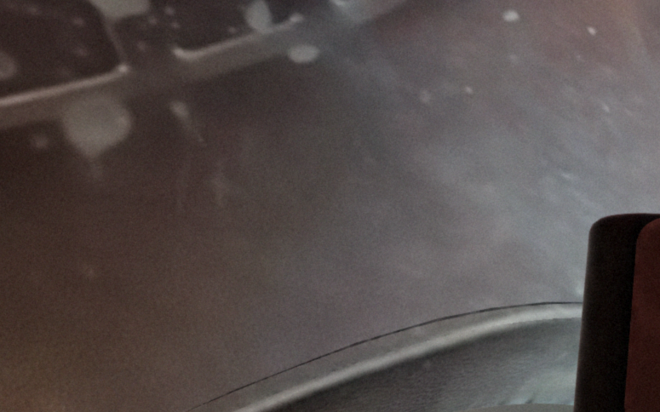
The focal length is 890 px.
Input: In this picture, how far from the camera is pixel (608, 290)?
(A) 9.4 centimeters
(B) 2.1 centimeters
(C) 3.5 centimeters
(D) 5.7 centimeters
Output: A
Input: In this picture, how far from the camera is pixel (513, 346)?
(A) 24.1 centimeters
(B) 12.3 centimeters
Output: A
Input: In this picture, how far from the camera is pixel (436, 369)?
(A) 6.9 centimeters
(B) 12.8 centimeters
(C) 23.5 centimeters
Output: C
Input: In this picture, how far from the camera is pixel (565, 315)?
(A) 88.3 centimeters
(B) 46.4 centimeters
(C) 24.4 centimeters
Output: C
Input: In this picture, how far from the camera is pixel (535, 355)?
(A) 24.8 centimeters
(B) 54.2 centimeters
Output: A
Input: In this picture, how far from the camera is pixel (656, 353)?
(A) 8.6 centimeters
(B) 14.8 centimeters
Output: A
